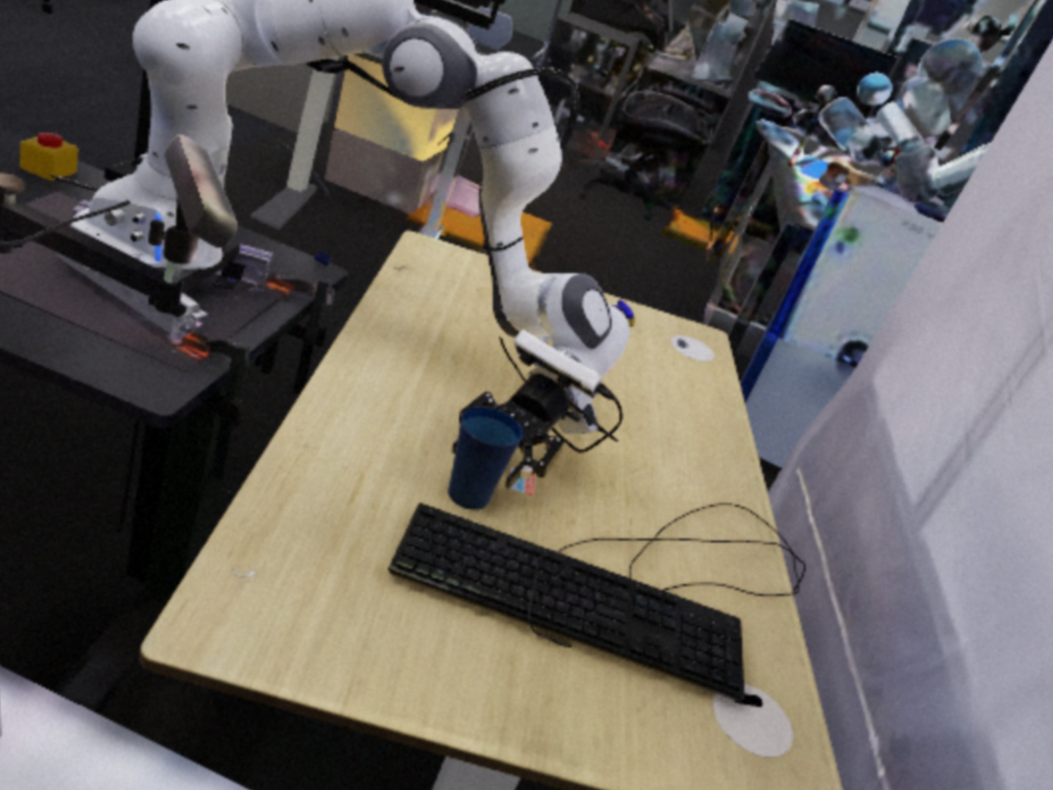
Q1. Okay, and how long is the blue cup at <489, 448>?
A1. About 5.5 inches.

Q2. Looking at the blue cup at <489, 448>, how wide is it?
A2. About 2.8 inches.

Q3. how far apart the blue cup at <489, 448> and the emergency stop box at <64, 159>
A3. About 40.8 inches.

